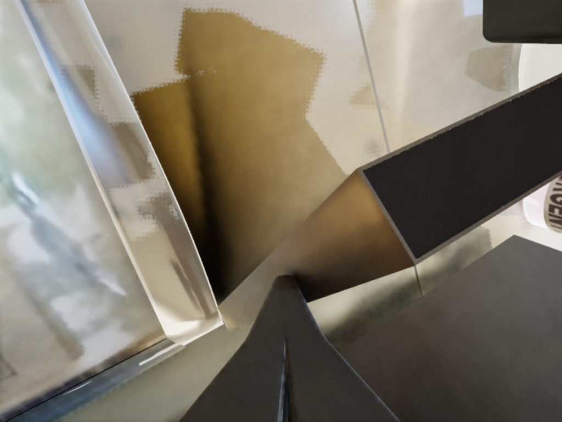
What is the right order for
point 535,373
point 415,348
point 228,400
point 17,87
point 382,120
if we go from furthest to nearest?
point 382,120, point 415,348, point 535,373, point 17,87, point 228,400

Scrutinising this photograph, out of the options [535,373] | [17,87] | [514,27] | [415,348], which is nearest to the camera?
[514,27]

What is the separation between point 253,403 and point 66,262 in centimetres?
17.0

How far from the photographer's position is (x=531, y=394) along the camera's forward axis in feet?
0.72

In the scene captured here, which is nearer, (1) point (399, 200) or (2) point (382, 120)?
(1) point (399, 200)

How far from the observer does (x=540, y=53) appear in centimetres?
31.1

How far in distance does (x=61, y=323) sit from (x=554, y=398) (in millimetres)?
262

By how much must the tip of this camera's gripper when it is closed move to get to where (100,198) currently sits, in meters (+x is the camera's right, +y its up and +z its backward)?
(-0.089, 0.029, -0.082)

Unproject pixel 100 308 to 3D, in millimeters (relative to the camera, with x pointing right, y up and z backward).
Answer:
(-96, -52, -213)

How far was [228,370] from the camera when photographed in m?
0.07

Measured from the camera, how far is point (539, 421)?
0.21m

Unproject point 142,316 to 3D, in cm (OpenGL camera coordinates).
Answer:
(-7.8, -6.0, -22.7)

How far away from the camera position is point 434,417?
227mm

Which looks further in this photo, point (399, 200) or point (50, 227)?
point (50, 227)

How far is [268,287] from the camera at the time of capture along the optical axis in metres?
0.14

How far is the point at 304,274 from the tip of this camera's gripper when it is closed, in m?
0.02

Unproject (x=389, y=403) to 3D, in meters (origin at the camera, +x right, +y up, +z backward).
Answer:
(0.066, -0.116, -0.243)

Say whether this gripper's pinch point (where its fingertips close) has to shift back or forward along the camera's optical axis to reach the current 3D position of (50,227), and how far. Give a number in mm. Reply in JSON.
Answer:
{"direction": "forward", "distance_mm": 75}

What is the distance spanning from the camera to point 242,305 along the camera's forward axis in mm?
192

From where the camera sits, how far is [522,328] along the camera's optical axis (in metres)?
0.26

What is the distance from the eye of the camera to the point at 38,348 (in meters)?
0.20

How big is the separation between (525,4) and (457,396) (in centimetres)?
21.2

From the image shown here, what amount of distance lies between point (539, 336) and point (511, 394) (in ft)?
0.15

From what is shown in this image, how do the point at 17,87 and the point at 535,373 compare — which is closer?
the point at 17,87

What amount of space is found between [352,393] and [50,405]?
0.23m

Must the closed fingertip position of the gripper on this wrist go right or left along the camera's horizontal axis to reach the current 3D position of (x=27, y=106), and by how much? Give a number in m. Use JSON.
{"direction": "left", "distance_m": 0.111}
